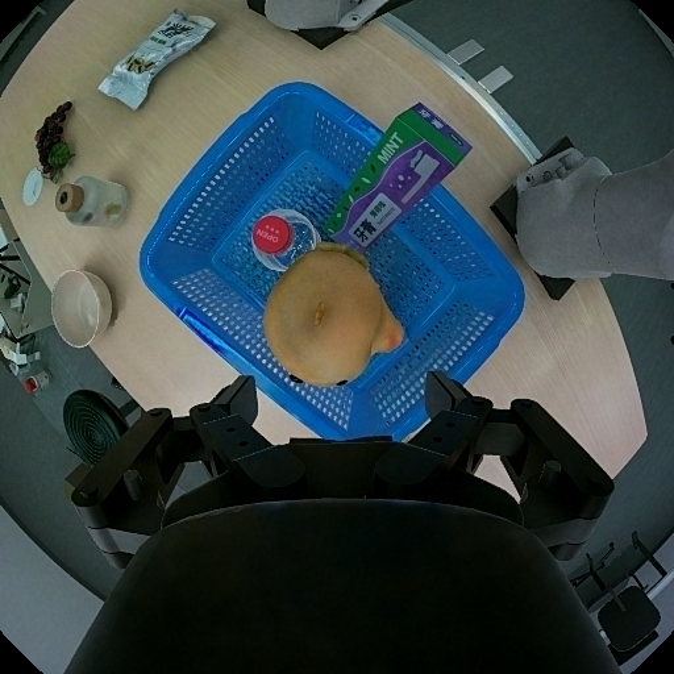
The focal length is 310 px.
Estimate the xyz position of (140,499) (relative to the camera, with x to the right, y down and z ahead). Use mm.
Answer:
(-53, 44, 63)

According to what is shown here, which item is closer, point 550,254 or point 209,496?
point 209,496

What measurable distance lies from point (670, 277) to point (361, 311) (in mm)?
289

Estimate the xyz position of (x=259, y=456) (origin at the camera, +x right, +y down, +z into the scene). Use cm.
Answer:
(-1.7, 2.7, 6.5)

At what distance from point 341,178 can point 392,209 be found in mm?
136

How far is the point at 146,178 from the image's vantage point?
1.138 feet

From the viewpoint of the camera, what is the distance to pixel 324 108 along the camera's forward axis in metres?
0.242

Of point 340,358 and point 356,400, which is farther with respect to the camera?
point 356,400

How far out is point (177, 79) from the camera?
1.010 feet

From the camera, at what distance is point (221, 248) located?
14.58 inches

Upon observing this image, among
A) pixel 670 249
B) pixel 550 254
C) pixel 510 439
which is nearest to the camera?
pixel 510 439

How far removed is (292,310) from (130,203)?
37.3 centimetres

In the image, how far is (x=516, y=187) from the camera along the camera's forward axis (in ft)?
1.087

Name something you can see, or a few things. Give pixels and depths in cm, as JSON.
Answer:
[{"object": "white snack bag", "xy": [182, 30], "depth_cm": 26.0}, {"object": "blue basket", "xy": [282, 100], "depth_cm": 24.3}, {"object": "frosted bottle", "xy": [98, 203], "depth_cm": 28.8}, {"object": "bowl", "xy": [78, 287], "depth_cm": 36.8}, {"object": "plush duck", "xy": [329, 323], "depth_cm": 18.1}]

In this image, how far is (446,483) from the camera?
0.209 ft

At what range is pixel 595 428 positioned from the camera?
0.448 meters

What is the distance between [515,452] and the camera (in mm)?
96

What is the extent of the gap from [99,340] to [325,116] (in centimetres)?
46.7
